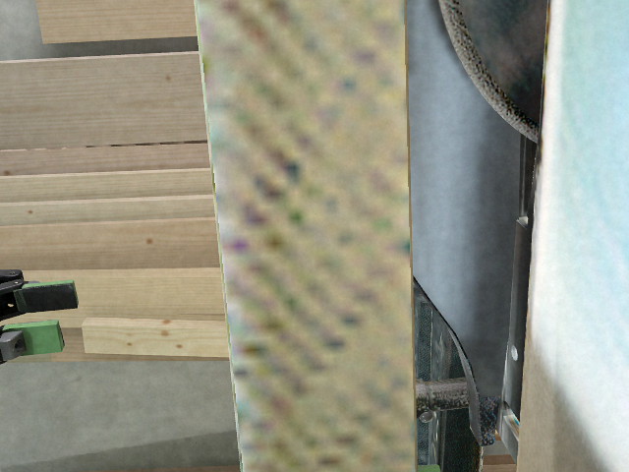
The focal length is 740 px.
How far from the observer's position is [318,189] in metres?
0.107

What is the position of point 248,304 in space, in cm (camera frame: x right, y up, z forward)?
(-1.0, -1.0, 11.1)

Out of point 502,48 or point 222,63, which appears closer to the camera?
point 222,63

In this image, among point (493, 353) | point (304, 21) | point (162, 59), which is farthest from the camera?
point (162, 59)

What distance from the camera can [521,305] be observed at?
1.326ft

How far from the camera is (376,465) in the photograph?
120 mm

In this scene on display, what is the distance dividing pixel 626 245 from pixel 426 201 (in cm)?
16.1

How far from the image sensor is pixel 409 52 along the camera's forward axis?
353mm

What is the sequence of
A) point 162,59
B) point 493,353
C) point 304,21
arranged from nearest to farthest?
point 304,21 → point 493,353 → point 162,59

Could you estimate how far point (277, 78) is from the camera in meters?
0.103

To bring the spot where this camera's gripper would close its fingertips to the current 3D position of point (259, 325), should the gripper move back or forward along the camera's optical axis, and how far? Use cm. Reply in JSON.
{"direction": "back", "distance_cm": 4.0}

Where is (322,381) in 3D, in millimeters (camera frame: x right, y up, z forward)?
(1, -23, 116)

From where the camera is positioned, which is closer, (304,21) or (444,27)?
(304,21)

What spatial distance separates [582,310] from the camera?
0.876 ft

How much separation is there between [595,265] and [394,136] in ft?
0.567

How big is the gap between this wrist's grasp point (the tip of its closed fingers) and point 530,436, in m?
0.204

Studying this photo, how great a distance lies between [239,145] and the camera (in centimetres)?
10.5

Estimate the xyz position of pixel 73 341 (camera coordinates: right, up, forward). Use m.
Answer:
(-0.637, -0.279, 1.950)

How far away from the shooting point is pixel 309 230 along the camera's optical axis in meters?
0.109

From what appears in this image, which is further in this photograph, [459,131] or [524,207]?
[524,207]

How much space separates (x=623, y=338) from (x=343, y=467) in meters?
0.154

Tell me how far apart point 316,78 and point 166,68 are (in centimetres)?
184.4

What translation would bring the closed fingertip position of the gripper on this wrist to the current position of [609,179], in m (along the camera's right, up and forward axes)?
(0.091, 0.076, 0.086)

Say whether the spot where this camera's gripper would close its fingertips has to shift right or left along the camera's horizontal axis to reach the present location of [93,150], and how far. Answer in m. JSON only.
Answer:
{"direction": "left", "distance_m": 0.583}

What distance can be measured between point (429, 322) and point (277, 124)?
55.8cm

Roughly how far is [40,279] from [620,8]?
1883 millimetres

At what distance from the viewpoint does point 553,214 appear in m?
0.282
